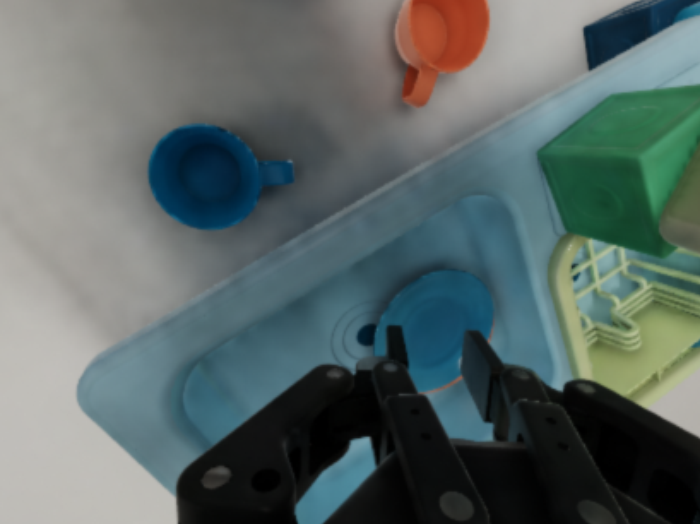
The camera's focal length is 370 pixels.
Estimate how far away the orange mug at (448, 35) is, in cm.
23.3
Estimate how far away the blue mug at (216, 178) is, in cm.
20.4
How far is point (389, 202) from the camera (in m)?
0.171
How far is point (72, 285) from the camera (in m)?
0.223
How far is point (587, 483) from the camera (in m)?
0.072
